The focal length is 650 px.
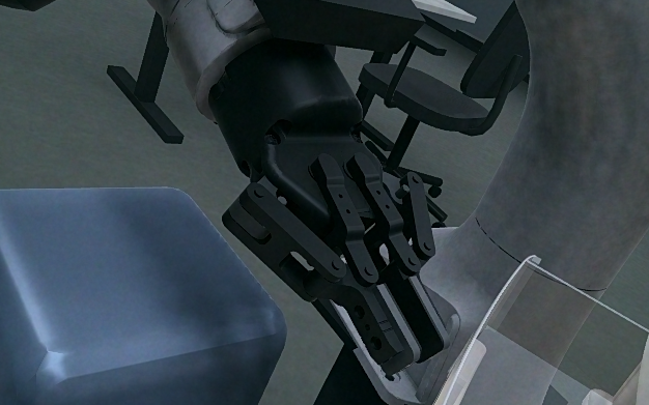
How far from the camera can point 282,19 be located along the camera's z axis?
28.9 centimetres

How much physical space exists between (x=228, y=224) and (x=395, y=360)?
9.9cm

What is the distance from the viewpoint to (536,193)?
1.428ft

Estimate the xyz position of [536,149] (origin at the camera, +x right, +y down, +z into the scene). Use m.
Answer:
(0.142, -0.035, 0.433)

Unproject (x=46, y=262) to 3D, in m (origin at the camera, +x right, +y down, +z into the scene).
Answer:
(-0.188, 0.041, 0.436)

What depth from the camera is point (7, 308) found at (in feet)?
1.311

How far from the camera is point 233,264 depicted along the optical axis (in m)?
0.517

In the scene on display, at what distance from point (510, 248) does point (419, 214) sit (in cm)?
12.8

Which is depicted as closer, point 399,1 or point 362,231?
point 362,231

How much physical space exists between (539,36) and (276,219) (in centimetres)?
20.9

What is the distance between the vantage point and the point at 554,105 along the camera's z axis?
0.410 m

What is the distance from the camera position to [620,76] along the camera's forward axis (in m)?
0.370

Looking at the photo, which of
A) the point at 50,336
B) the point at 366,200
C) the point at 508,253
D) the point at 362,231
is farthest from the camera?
the point at 508,253

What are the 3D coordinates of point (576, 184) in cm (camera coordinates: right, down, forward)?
(16.2, -1.1, 41.8)

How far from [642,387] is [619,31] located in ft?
0.623

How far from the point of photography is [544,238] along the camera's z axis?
1.436ft

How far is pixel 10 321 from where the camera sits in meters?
0.393

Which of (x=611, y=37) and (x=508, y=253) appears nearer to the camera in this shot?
(x=611, y=37)

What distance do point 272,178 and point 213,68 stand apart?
7.3cm

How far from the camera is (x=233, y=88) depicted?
0.331 m

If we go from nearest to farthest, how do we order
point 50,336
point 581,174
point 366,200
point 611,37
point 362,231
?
point 362,231 → point 366,200 → point 611,37 → point 50,336 → point 581,174

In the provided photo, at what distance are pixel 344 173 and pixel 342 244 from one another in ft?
0.155
